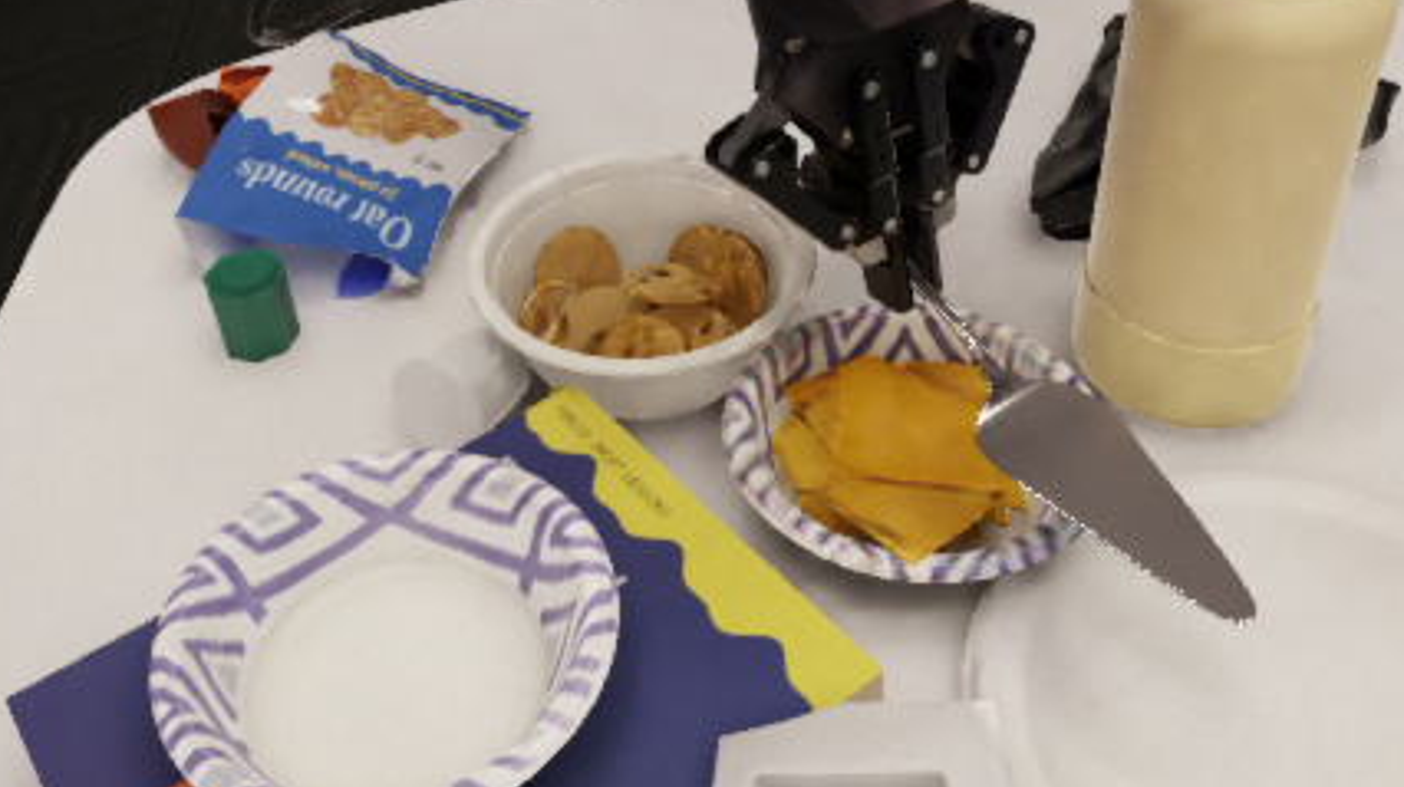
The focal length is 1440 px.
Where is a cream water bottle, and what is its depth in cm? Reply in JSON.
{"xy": [1188, 265], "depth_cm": 56.0}
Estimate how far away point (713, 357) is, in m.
0.582
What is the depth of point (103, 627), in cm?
57.4
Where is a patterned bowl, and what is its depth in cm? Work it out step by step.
Location: (360, 719)
Opposite edges: (168, 753), (599, 537)
Apparent size = √((599 - 168)² + (753 - 537)²) = 482 px
Actual size ≈ 14.9 cm
Distance = focal length × actual size / apparent size = 1440 × 14.9 / 482 = 44.5 cm
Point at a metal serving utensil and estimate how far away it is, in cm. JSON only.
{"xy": [1132, 515], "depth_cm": 47.6}
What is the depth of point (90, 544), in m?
0.609
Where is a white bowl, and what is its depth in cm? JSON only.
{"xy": [677, 199], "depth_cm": 70.0}
